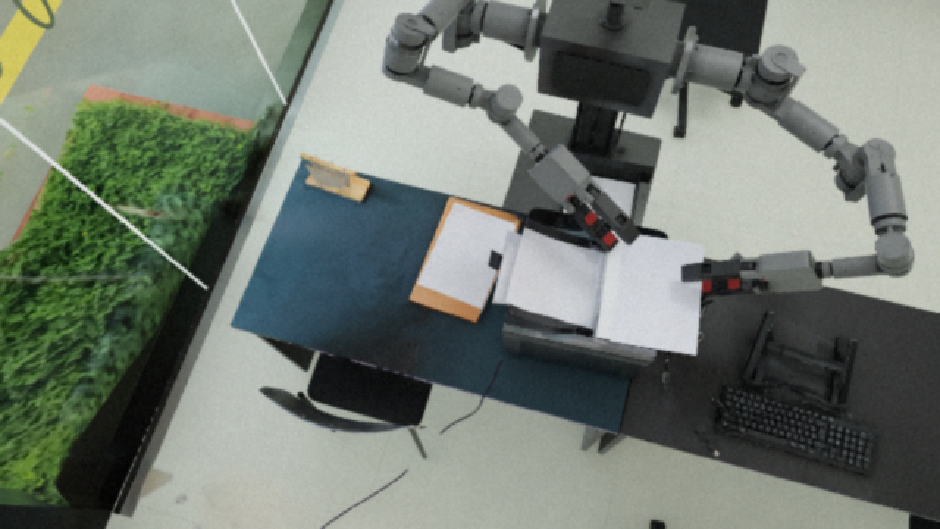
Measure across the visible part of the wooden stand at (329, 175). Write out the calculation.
Physical span ≈ 20.6 cm
Opposite edges: (307, 167), (368, 189)
Span in the image = √((368 − 307)² + (189 − 167)²) = 65 px
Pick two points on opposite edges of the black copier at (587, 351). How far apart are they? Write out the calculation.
Physical span ≈ 40.9 cm
Opposite edges: (503, 326), (644, 368)
Span in the image = √((644 − 503)² + (368 − 326)²) = 147 px
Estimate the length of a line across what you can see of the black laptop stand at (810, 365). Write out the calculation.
Physical span ≈ 27.5 cm
Opposite edges: (753, 346), (851, 379)
Span in the image = √((851 − 753)² + (379 − 346)²) = 103 px
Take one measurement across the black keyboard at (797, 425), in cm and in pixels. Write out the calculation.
Physical span ≈ 13.4 cm
Opposite edges: (790, 452), (803, 407)
Span in the image = √((803 − 790)² + (452 − 407)²) = 47 px
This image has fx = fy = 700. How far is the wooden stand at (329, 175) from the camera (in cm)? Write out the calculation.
Distance from the camera = focal length × physical span / span in the image = 700 × 20.6 / 65 = 221.8 cm
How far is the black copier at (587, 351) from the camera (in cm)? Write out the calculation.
Distance from the camera = focal length × physical span / span in the image = 700 × 40.9 / 147 = 194.8 cm
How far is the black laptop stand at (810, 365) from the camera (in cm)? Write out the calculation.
Distance from the camera = focal length × physical span / span in the image = 700 × 27.5 / 103 = 186.9 cm
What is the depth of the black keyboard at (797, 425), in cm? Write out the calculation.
Distance from the camera = focal length × physical span / span in the image = 700 × 13.4 / 47 = 199.6 cm
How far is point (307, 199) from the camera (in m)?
2.302
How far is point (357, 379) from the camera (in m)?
2.362
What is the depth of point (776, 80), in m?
1.670
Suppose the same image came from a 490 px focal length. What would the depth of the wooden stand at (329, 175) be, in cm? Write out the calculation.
Distance from the camera = focal length × physical span / span in the image = 490 × 20.6 / 65 = 155.3 cm
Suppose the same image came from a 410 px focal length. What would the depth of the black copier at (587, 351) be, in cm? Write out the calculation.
Distance from the camera = focal length × physical span / span in the image = 410 × 40.9 / 147 = 114.1 cm
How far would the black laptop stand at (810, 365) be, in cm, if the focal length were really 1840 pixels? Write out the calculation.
Distance from the camera = focal length × physical span / span in the image = 1840 × 27.5 / 103 = 491.3 cm
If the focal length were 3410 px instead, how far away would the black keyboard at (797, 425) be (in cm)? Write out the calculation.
Distance from the camera = focal length × physical span / span in the image = 3410 × 13.4 / 47 = 972.2 cm
